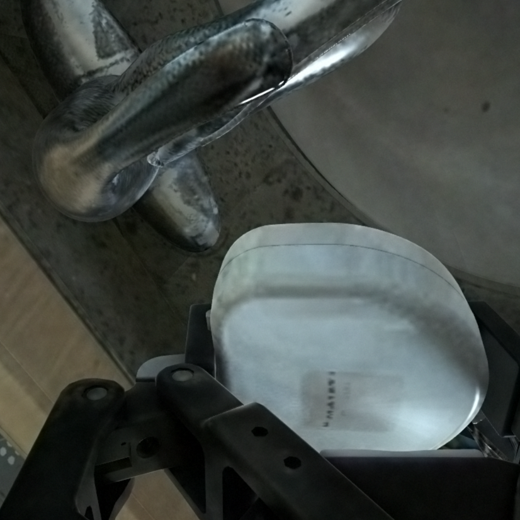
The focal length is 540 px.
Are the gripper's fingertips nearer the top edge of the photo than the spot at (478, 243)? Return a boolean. False.
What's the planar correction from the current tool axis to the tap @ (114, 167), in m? 0.07 m left and 0.04 m up.
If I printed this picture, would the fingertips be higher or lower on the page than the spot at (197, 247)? Lower.
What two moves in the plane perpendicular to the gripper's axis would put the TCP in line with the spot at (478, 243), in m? 0.13 m right and 0.03 m down.
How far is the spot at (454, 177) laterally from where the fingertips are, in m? 0.13 m right.
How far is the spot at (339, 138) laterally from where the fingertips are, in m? 0.04 m right.
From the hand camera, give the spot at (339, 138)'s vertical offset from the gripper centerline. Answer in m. 0.02 m up.
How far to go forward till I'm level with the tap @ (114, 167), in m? 0.03 m.
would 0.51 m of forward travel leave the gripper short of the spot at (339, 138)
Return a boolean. False
